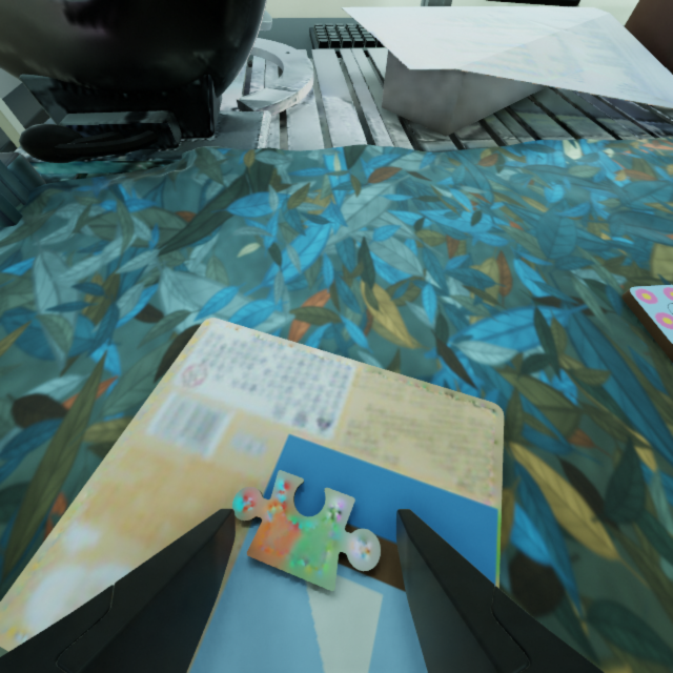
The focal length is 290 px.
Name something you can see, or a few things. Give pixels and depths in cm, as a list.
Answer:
- white paper (422, 36): 27.0 cm

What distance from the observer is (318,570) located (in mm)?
93

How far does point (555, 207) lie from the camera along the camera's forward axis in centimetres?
21.4

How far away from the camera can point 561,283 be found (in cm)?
17.4

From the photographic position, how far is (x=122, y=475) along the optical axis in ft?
0.359

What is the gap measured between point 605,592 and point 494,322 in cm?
11.1

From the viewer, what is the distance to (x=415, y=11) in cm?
32.5

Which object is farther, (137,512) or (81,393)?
(81,393)

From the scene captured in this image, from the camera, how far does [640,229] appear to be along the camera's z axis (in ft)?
0.655

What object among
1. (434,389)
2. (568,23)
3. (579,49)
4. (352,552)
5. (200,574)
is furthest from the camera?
(568,23)

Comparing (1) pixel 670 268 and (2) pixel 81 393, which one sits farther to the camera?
(1) pixel 670 268

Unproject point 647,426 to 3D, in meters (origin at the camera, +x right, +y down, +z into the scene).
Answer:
(0.136, 0.039, 0.129)

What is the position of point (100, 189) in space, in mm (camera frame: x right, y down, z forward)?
(-163, -101, 203)

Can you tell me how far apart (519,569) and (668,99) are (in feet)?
1.368

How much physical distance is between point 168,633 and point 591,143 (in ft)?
1.346

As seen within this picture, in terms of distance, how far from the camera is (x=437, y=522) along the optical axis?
0.338ft

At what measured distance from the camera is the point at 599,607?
0.096 m

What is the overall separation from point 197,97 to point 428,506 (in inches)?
12.17
